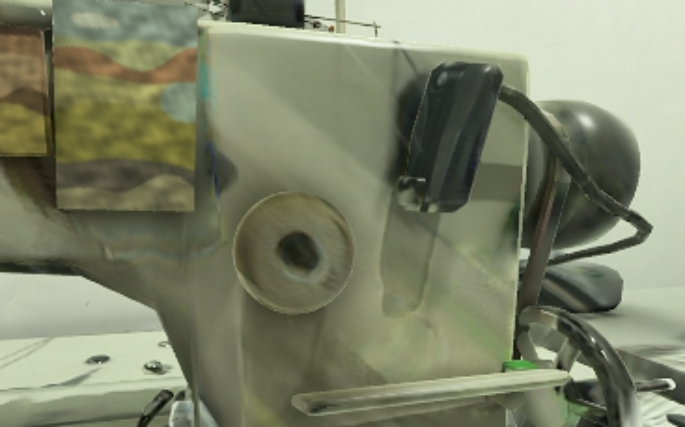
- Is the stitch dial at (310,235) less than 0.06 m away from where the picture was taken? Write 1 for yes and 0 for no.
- 0
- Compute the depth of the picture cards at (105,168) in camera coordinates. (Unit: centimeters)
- 13.9 cm
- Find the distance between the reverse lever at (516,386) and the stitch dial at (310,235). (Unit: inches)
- 3.8 in
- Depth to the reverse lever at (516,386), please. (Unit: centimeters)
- 15.6 cm
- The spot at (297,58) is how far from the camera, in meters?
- 0.164 m
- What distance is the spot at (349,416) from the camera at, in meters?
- 0.165 m
